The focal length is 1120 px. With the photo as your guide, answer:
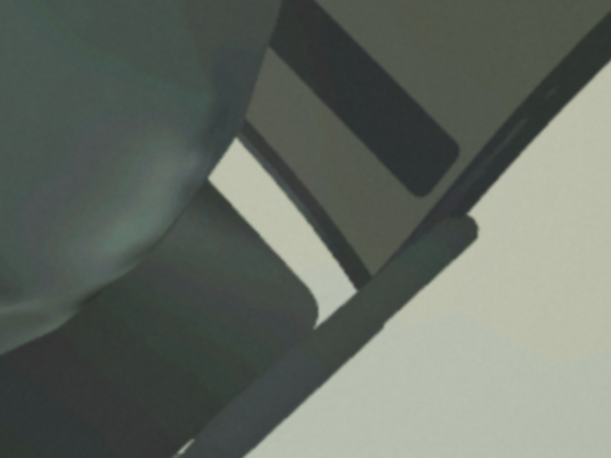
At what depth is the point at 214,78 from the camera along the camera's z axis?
716 mm

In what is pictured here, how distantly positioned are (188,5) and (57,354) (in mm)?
356

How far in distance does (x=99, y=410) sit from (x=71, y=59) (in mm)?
350

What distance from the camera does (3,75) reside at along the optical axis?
0.648 metres

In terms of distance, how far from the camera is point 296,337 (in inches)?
40.44

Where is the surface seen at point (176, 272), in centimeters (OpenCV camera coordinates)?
(-11.5, 3.8, 99.4)

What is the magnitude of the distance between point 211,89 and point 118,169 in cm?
8.0

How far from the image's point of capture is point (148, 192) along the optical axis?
728 millimetres

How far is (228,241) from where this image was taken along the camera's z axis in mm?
1035

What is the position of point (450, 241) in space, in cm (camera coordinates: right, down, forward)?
(11.5, 1.0, 89.9)

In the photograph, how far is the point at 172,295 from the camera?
0.980 meters

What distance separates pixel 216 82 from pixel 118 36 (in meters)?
0.087

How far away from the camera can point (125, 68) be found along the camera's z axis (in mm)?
664

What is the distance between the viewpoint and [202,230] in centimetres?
102.9

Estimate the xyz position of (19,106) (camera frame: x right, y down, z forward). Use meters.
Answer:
(-0.169, -0.073, 0.652)

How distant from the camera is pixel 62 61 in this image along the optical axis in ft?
2.128
